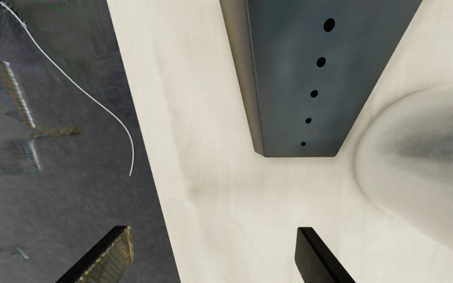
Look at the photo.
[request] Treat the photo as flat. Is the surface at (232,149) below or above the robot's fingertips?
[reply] The surface at (232,149) appears above the robot's fingertips in the photo.
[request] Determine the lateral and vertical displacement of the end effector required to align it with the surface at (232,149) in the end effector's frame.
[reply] 11 mm to the right and 41 mm up, roughly.
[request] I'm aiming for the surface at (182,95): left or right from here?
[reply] For the surface at (182,95), it's left.
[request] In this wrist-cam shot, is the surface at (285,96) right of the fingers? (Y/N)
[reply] Y
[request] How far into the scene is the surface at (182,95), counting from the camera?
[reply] Approximately 100 mm.
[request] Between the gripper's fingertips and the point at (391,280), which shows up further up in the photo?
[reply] The gripper's fingertips are further up in the photo.
